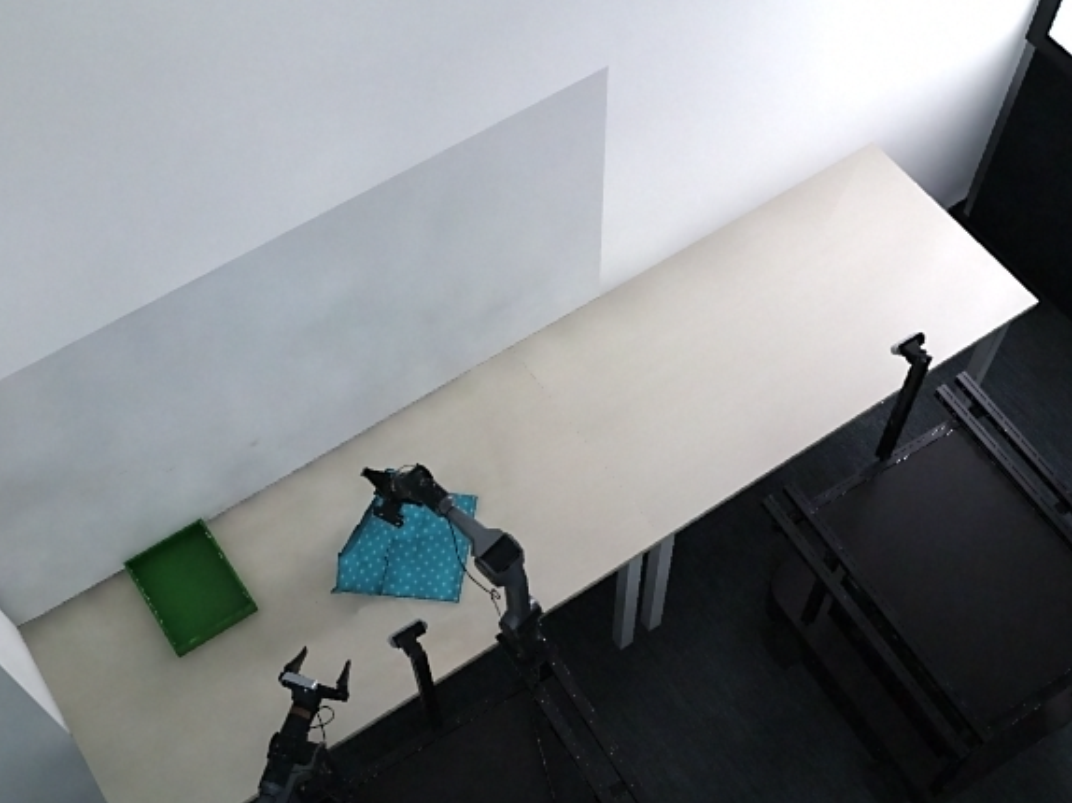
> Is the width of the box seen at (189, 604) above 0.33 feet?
yes
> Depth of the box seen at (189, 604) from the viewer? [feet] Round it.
12
